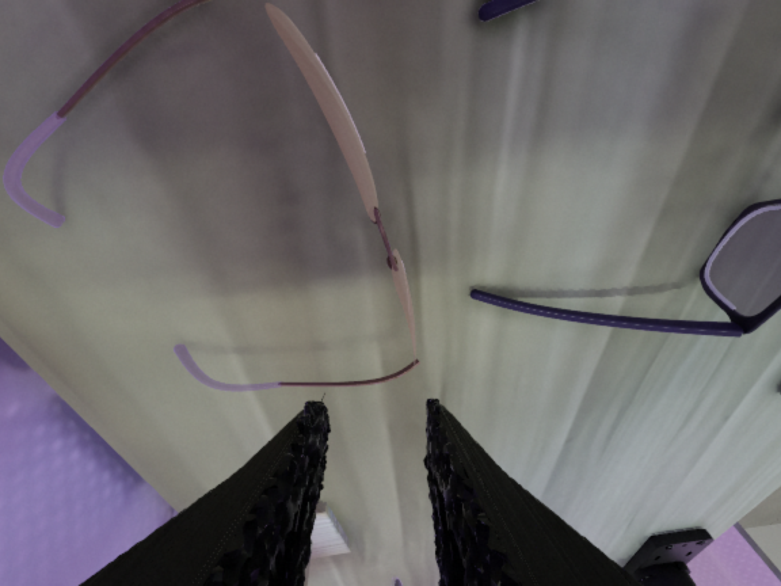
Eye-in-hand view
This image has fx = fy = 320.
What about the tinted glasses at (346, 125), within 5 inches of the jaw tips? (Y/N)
Y

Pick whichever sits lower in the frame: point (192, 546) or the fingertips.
point (192, 546)

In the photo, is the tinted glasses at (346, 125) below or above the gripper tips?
above

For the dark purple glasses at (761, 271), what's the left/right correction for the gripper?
right: 6.7 inches

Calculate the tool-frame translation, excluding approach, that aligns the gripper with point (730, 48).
right: 5.0 inches / up: 4.1 inches

